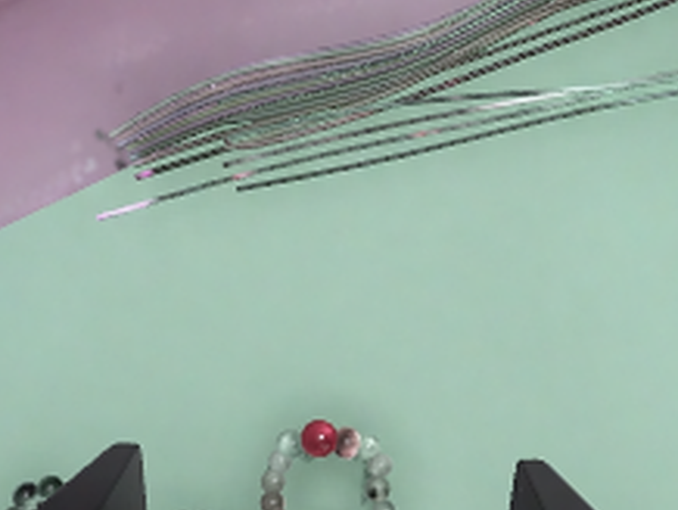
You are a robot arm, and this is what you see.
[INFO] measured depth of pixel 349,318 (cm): 19.9
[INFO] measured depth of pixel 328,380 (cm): 19.7
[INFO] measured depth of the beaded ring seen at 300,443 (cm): 18.9
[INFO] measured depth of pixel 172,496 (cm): 19.2
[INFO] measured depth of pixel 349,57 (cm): 20.7
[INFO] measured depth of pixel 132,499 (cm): 11.0
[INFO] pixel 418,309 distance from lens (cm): 20.0
